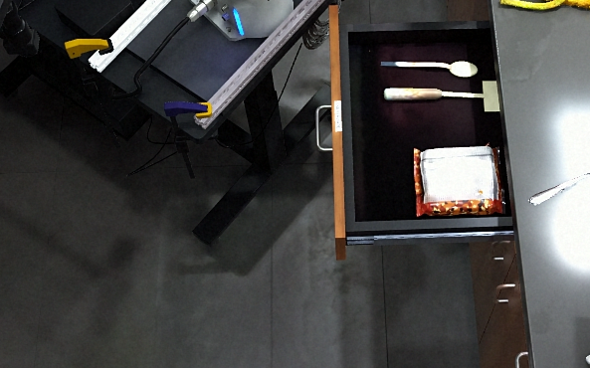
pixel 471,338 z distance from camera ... 260 centimetres
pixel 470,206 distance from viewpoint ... 186 centimetres
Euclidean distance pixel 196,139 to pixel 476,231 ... 57 centimetres
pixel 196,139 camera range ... 195 centimetres
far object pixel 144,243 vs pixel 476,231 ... pixel 144,243
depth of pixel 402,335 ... 262 centimetres
